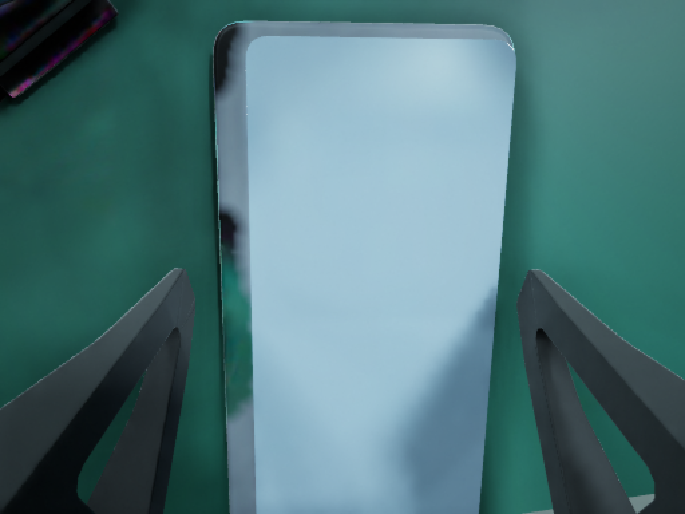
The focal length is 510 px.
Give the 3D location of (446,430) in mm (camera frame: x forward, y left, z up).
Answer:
(150, -30, -51)

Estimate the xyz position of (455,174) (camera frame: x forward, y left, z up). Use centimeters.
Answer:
(13.4, -3.0, 2.2)

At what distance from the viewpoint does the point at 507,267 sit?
0.148 metres

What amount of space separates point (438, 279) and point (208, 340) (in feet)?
0.232

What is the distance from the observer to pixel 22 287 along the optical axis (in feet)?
0.492

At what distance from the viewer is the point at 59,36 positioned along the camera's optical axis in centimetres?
13.0

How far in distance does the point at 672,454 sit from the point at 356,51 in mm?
106

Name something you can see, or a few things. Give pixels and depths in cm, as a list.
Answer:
- mobile phone (356, 418): 14.9 cm

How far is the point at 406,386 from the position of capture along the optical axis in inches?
5.78

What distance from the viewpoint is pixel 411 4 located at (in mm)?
134

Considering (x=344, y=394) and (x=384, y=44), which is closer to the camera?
(x=384, y=44)

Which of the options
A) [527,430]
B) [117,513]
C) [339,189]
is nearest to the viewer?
[117,513]

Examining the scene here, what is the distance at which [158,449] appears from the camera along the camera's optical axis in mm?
117

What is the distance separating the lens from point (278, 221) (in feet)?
0.449

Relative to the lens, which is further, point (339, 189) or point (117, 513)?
point (339, 189)

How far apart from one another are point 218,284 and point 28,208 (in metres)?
0.057

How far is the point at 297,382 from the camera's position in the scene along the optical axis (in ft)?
0.481

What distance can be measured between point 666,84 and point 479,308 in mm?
78
